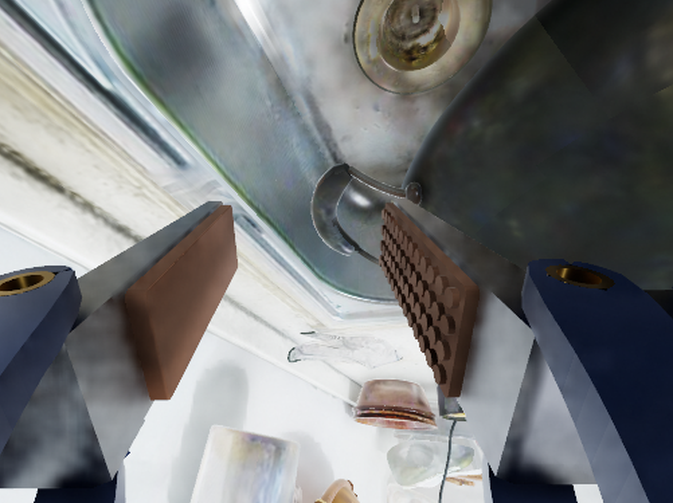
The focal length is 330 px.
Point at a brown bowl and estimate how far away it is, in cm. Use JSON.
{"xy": [409, 424], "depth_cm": 70.6}
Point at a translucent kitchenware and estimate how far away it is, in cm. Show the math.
Location: (421, 467)
Opposite edges: (411, 435), (431, 480)
Apparent span = √((431 − 411)² + (480 − 435)²) = 49 px
Actual span ≈ 10.9 cm
Depth = focal length × actual span / apparent span = 330 × 10.9 / 49 = 73.4 cm
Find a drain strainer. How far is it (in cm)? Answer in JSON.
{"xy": [423, 24], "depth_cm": 30.6}
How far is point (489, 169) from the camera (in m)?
0.144
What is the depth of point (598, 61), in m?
0.110
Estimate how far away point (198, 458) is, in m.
0.336
